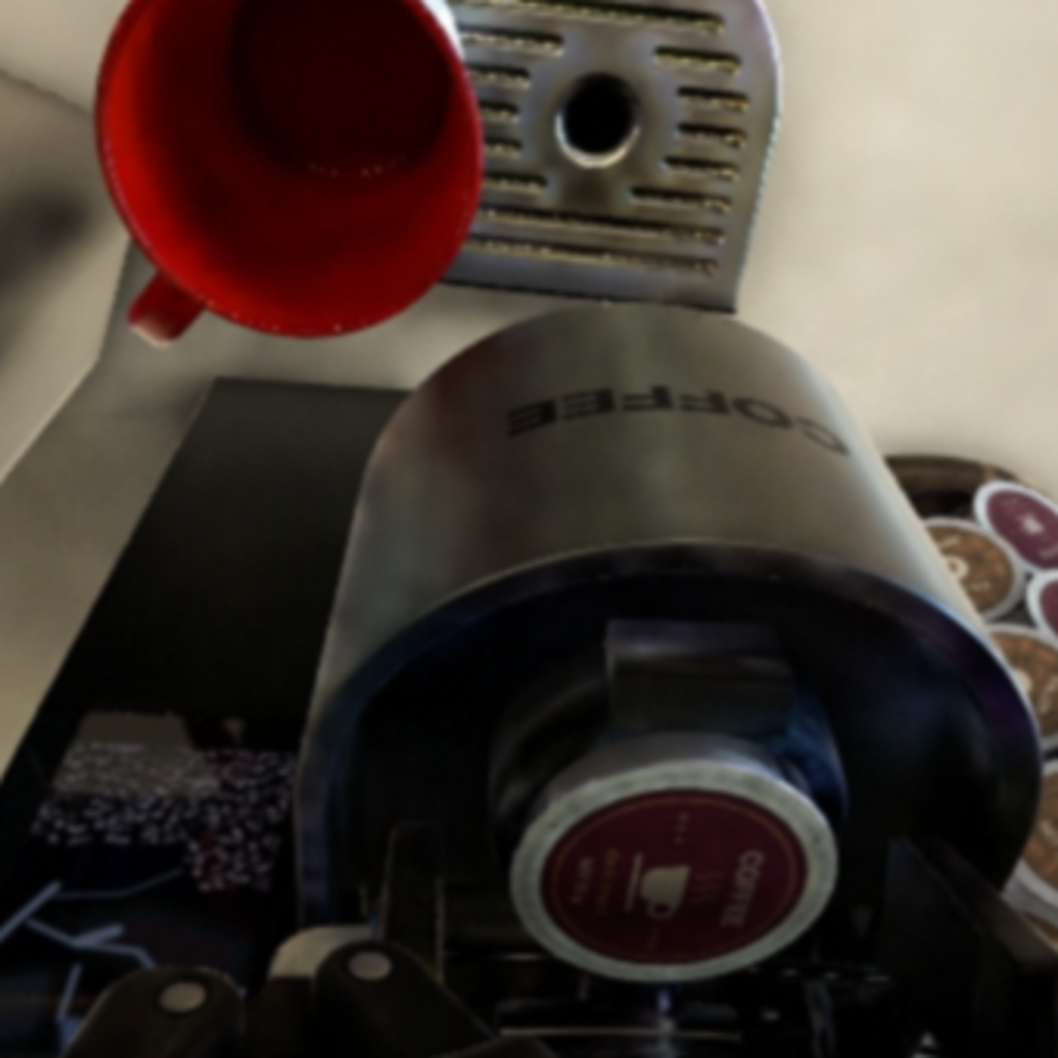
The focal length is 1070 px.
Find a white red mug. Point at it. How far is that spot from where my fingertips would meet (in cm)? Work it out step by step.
Where the fingertips would meet: at (650, 870), depth ≈ 16.7 cm
White red mug: at (303, 216), depth ≈ 32.7 cm
Forward = object depth - fingertip depth = 32.7 - 16.7 = 16.0 cm
Right of the fingertips ≈ -8.2 cm
Down from the fingertips ≈ -15.7 cm
Total distance = √(forward² + right² + down²) = √(16.0² + (-8.2)² + (-15.7)²) = 23.9 cm
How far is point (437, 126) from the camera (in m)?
0.34
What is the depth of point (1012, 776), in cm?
16.7
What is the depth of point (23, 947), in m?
0.22
